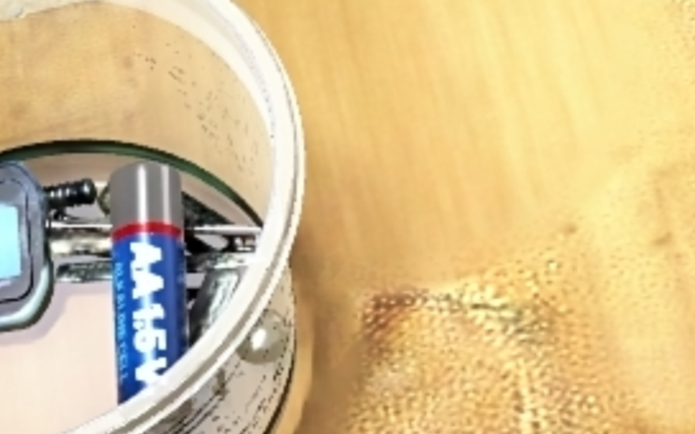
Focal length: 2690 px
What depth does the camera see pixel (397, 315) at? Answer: Approximately 20.6 inches.
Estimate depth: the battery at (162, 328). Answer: The camera is 19.8 inches from the battery at (162, 328).
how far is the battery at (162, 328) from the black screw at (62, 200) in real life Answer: Around 2.0 inches, point to point.
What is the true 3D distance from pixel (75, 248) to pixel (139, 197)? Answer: Roughly 0.9 inches.
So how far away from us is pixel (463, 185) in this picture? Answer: I'd say 21.2 inches.
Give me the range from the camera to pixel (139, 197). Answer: It's 20.3 inches away.
